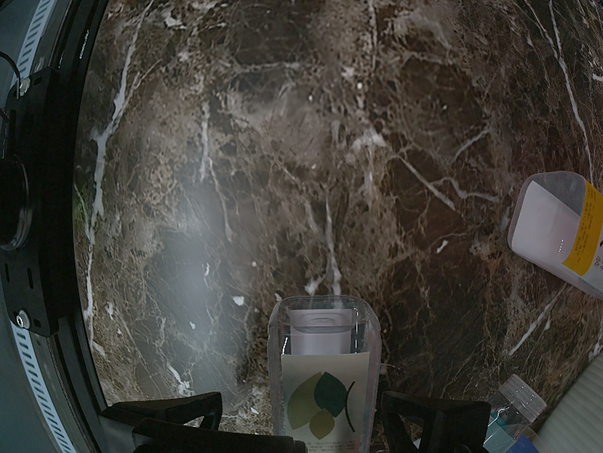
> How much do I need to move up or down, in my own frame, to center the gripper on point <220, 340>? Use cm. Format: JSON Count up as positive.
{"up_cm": 3}
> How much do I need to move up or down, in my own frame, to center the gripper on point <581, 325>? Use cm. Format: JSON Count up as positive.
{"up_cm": 2}
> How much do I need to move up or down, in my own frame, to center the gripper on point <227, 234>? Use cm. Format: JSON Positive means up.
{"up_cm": 10}
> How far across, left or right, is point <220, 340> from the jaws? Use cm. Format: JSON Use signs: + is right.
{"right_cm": -5}
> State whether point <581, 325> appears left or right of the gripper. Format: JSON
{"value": "right"}
